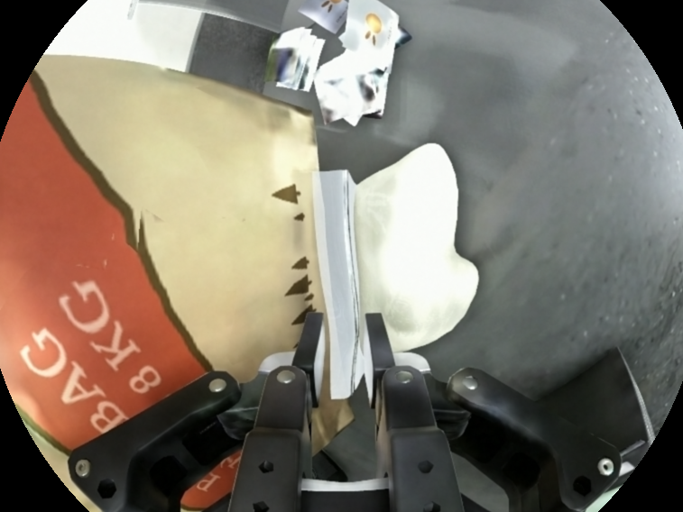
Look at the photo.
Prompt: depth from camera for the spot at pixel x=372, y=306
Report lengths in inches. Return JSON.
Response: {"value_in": 6.5}

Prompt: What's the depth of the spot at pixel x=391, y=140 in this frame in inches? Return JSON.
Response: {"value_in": 6.7}

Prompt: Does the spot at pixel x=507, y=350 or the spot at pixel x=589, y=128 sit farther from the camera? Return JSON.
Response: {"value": "spot at pixel x=507, y=350"}

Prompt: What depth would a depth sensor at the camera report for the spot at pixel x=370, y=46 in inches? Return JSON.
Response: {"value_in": 5.0}

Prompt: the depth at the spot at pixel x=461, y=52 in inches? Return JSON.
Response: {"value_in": 4.6}

